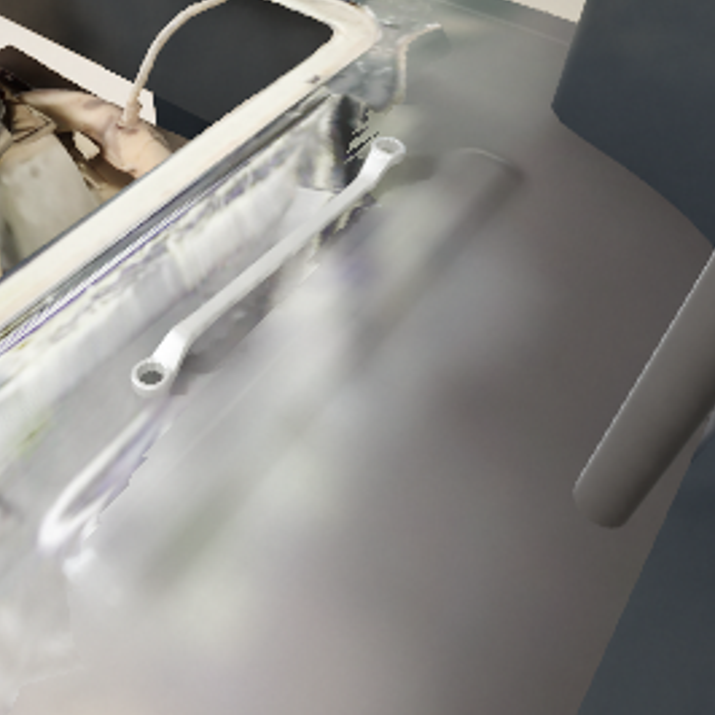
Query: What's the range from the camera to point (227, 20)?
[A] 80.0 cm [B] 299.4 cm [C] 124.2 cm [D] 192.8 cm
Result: A
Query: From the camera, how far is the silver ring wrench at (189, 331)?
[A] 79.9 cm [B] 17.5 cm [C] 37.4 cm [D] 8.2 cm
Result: C
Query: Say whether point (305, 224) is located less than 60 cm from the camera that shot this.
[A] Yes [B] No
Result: A
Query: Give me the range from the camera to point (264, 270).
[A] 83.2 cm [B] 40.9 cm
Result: B
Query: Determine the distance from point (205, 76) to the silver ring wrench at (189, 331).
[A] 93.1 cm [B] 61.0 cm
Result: B
